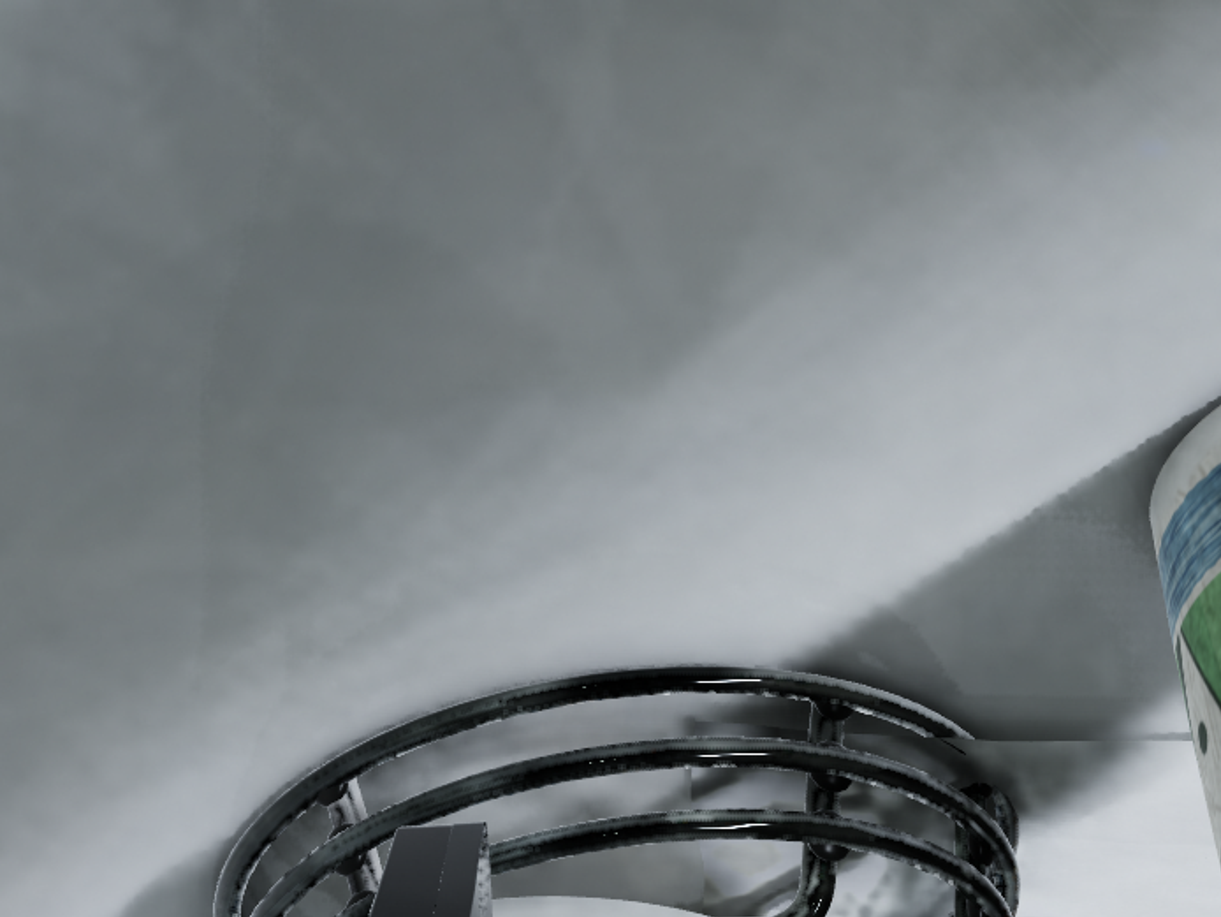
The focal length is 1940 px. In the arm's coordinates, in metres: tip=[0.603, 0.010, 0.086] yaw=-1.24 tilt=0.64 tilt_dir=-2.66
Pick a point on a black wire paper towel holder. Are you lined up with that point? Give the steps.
Black wire paper towel holder: pixel (829, 773)
Going straight down, the gripper lands at: (762, 19)
Gap right in the image ≈ 0.017 m
Gap up in the image ≈ -0.148 m
Image right, in the arm's axes = (cos(yaw), sin(yaw)) = (cos(-1.24), sin(-1.24)) = (0.325, -0.946)
Image up, in the arm's axes = (-sin(yaw), cos(yaw)) = (0.946, 0.325)
Move = gap right · image right + gap up · image up = 0.017 · (0.325, -0.946) + (-0.148) · (0.946, 0.325) = (-0.134, -0.064) m
Target = tip + move = (0.603, 0.010) + (-0.134, -0.064) = (0.469, -0.054) m
Distance to move = √((-0.134)² + (-0.064)²) = 0.148 m
Lined up (within 0.02 m)? 0.148 ≥ 0.02, so no
